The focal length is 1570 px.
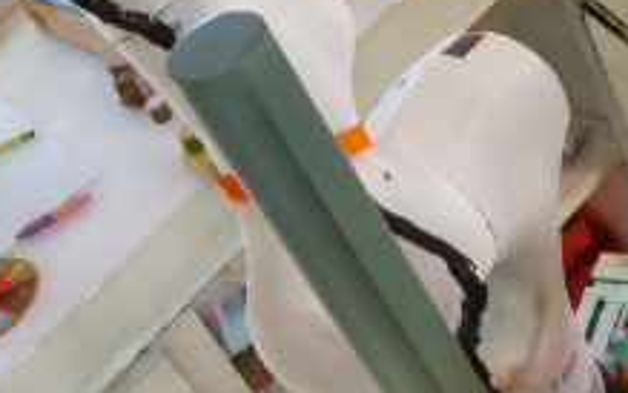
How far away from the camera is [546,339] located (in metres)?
0.95

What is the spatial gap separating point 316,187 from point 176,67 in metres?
0.05

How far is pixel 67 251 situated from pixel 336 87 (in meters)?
0.52

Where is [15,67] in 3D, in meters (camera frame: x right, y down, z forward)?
(-0.290, -0.126, 1.556)

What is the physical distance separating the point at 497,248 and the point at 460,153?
61mm

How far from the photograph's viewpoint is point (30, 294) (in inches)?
50.32

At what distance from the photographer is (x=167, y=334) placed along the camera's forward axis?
4.421ft

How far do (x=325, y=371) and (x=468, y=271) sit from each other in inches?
4.13

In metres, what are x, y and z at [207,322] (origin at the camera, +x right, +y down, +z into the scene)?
(-0.107, 0.128, 1.610)

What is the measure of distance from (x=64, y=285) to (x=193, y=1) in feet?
1.67

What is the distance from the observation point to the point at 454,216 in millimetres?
864

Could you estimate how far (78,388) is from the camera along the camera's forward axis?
1.27 metres

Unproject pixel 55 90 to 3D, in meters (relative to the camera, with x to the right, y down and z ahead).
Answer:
(-0.241, -0.099, 1.492)

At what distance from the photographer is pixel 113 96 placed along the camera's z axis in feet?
4.73

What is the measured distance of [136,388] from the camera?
1.32 metres

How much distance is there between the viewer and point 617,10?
1.51m

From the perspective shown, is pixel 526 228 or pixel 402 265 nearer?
pixel 402 265

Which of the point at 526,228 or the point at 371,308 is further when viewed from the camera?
the point at 526,228

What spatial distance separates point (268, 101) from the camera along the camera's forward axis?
40.7cm

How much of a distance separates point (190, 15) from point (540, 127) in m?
0.22
